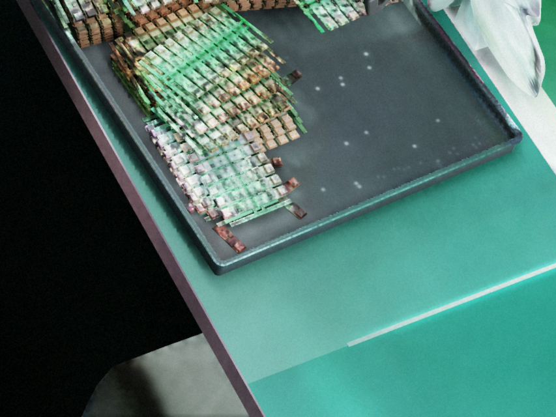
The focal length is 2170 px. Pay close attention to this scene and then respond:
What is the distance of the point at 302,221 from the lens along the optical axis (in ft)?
6.136

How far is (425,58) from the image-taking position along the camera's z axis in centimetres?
199.7

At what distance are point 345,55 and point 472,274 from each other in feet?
0.815

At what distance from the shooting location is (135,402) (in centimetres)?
205.1

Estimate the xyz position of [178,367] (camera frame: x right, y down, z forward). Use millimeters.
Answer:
(-96, 152, 2082)

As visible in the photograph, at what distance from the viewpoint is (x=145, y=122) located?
1.899m

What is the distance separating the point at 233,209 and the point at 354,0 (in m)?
0.220

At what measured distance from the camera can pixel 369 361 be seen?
180.7 centimetres

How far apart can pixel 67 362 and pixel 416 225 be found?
850 millimetres

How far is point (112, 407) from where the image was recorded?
2.041m

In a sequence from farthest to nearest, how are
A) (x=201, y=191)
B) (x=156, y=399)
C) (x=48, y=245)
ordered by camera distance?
(x=48, y=245)
(x=156, y=399)
(x=201, y=191)

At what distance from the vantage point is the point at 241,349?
179.1cm

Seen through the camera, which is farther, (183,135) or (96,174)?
(96,174)

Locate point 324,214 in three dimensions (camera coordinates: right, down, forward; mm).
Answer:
(41, 5, 1878)

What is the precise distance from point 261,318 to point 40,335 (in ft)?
2.902

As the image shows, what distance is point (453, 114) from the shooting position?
6.451 ft

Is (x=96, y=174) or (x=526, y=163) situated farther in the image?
(x=96, y=174)
